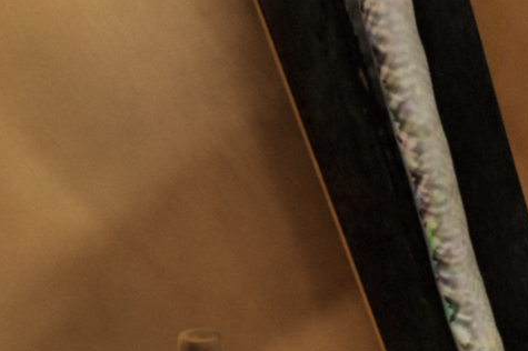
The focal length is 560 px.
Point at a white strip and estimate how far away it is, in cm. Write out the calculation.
Position in the image: (464, 318)
Edge pixels: (423, 235), (466, 223)
Span in pixels = √((466 − 423)² + (235 − 223)²) = 45 px
Physical span ≈ 1.5 cm
Depth = focal length × physical span ÷ span in pixels = 560 × 1.5 ÷ 45 = 18.7 cm
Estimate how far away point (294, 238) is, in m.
0.263
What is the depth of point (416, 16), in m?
0.189
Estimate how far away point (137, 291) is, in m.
0.264
